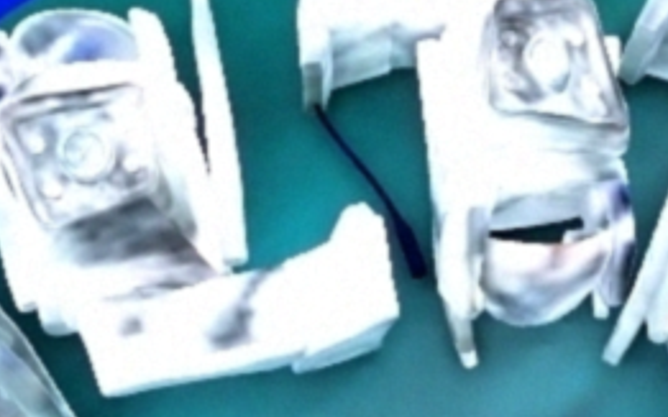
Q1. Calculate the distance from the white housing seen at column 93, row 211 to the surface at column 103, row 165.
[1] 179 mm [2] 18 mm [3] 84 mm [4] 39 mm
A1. [2] 18 mm

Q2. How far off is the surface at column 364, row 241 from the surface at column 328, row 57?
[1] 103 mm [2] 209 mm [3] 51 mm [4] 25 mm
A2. [1] 103 mm

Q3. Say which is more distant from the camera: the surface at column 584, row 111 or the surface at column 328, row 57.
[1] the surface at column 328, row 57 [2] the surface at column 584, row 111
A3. [1] the surface at column 328, row 57

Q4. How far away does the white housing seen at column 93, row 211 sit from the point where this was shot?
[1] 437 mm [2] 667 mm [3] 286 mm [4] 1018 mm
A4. [1] 437 mm

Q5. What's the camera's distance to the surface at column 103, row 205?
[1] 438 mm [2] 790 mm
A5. [1] 438 mm

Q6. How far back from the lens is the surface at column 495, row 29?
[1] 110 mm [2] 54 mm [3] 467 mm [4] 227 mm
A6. [3] 467 mm

